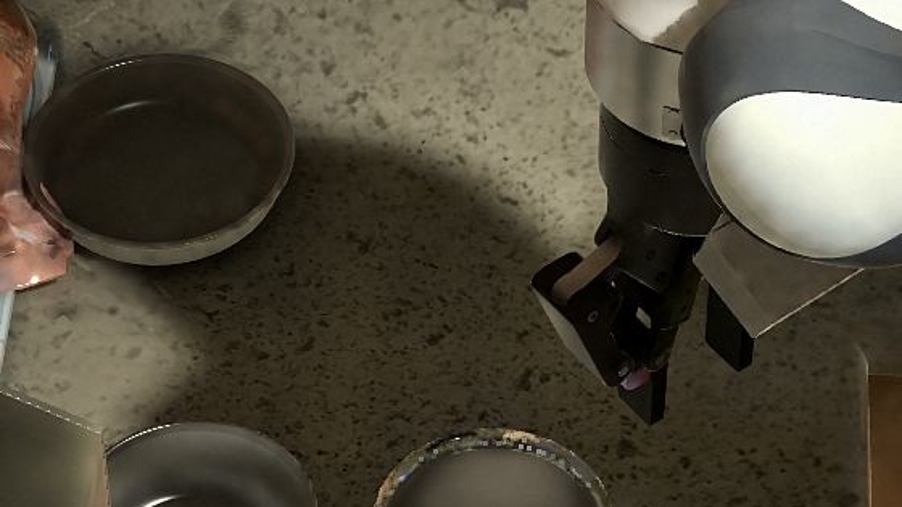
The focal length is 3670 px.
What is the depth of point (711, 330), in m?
1.462
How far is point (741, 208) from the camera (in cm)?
115.8
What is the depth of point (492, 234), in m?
1.805
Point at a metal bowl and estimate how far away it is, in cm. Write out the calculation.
Pixel: (139, 185)
Edge pixels: (22, 159), (294, 159)
Apparent span = 294 - 22 = 272 px
Actual span ≈ 13.3 cm
Depth = focal length * actual span / apparent span = 3670 * 13.3 / 272 = 179.5 cm
